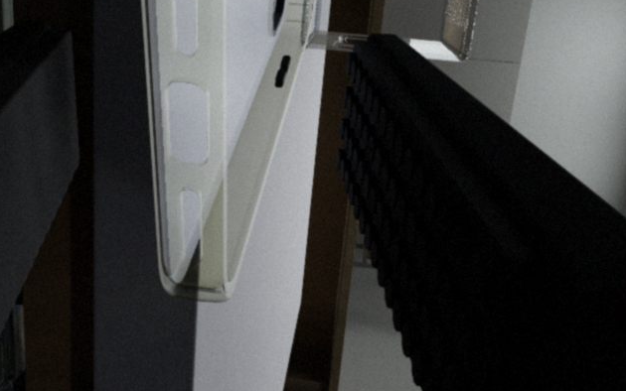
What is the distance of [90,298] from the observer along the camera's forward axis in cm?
15.6

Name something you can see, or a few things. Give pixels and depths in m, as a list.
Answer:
- translucent lavender phone case (192,57): 0.091 m

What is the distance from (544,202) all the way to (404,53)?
4.4cm

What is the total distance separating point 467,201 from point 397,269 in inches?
0.84

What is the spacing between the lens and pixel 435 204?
2.41 inches

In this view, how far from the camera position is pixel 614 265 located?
0.047 m

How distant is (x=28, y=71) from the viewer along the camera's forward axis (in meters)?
0.079

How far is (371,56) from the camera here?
96mm

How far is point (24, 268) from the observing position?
2.99 inches

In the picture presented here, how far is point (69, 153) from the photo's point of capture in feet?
0.324

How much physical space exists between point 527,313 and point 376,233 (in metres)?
0.037

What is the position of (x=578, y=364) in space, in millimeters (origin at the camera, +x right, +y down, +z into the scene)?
(15, 10, 43)

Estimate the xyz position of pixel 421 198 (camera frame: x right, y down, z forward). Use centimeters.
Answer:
(1.0, 0.0, 6.6)

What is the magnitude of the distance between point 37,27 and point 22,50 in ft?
0.035

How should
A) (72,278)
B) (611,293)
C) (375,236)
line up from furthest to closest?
(72,278)
(375,236)
(611,293)

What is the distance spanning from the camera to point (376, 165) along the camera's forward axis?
8.3 centimetres

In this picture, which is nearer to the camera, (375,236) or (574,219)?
(574,219)

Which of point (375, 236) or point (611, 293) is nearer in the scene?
point (611, 293)
